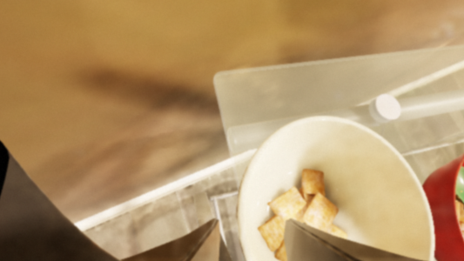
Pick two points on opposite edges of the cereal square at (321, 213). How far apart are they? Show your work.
Real size ~ 2.1 cm
Edge pixels: (308, 205), (332, 221)
Apparent size = sqrt((332 - 308)**2 + (221 - 205)**2) = 29 px
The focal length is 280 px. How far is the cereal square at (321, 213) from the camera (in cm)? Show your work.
Distance from the camera = focal length * real size / apparent size = 280 * 2.1 / 29 = 20.3 cm
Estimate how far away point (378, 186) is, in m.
0.190
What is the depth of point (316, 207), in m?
0.196
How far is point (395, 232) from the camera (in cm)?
17.7
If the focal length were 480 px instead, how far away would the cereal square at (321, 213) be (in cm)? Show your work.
Distance from the camera = focal length * real size / apparent size = 480 * 2.1 / 29 = 34.8 cm
